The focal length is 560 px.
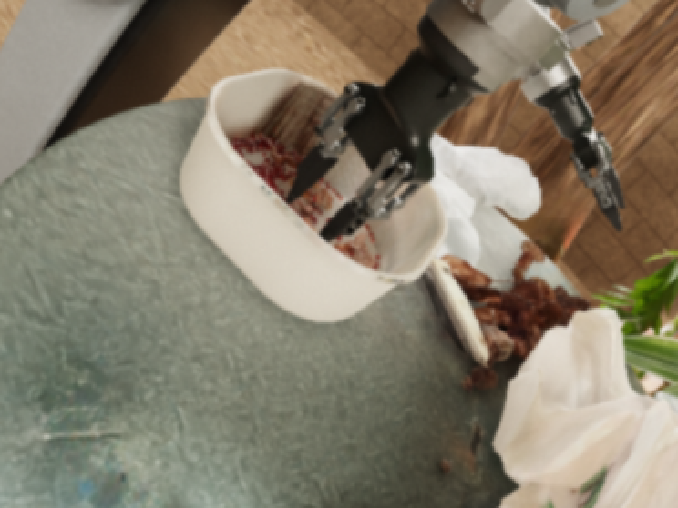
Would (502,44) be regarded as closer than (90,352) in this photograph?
No

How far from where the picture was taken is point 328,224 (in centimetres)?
43.0

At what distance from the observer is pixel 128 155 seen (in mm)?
410

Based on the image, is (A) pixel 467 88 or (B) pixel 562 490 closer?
(A) pixel 467 88

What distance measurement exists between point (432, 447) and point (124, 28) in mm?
443

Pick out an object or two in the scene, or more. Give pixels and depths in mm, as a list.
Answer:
- white handled knife (443,274): 563 mm
- husk (516,315): 587 mm
- potted plant (677,363): 670 mm

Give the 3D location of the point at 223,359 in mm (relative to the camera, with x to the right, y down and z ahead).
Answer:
(-72, 68, 350)

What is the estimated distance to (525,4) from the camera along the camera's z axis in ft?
0.961

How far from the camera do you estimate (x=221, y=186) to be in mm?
378

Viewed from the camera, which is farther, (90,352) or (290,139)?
(290,139)

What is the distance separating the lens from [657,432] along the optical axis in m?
0.324

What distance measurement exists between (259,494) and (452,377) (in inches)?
9.43

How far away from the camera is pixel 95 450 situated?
258 mm

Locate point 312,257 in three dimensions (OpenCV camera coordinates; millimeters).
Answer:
(-17, 2, 369)

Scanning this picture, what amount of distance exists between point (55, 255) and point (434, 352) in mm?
330

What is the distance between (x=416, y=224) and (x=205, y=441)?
292 millimetres

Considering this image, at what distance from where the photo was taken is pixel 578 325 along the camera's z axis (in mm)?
558

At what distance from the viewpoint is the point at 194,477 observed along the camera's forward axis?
0.285m
